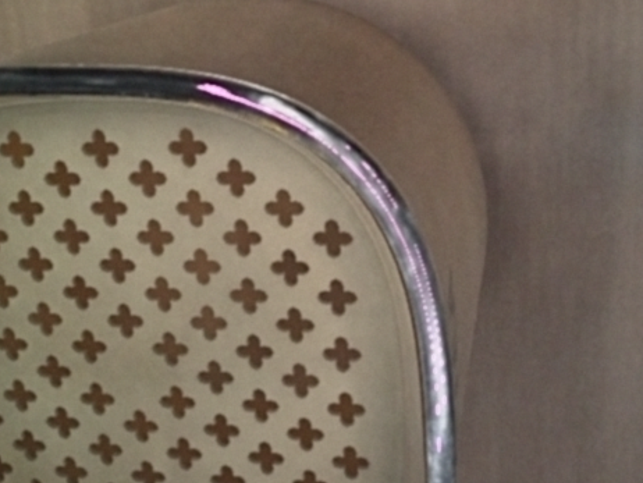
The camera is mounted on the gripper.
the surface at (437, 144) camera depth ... 26.1 cm
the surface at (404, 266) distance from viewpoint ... 19.4 cm
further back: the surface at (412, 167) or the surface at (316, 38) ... the surface at (316, 38)
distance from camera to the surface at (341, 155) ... 18.9 cm
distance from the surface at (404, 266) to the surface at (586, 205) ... 13.8 cm
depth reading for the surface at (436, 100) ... 28.8 cm
